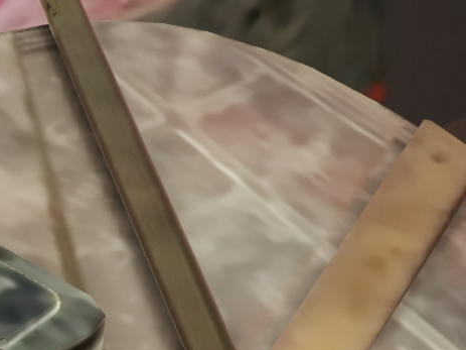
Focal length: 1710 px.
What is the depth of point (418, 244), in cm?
54.0
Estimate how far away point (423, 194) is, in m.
0.557
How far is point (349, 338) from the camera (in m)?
0.508
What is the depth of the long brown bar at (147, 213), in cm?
54.4
